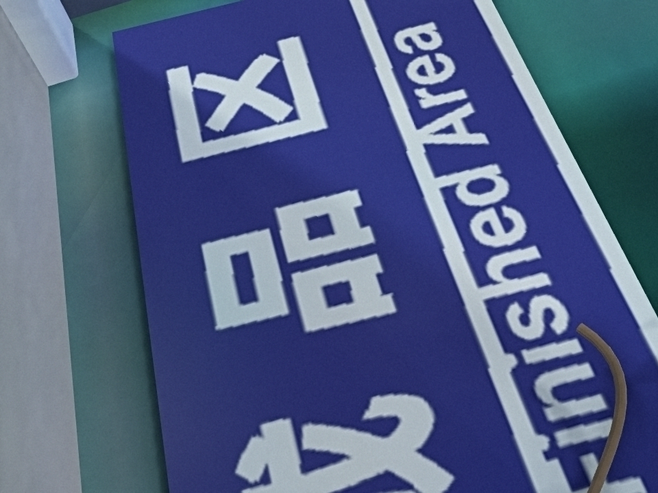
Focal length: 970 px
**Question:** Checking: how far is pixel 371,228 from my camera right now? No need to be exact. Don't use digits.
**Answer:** thirty-two centimetres

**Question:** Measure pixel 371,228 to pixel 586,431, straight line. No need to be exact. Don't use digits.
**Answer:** ten centimetres

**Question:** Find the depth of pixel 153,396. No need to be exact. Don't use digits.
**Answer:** thirty-one centimetres

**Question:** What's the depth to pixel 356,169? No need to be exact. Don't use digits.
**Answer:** thirty-four centimetres

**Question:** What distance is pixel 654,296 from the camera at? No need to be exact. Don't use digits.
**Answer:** twenty-nine centimetres

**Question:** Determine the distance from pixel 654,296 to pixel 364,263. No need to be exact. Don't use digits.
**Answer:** nine centimetres

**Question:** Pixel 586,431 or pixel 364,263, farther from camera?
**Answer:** pixel 364,263

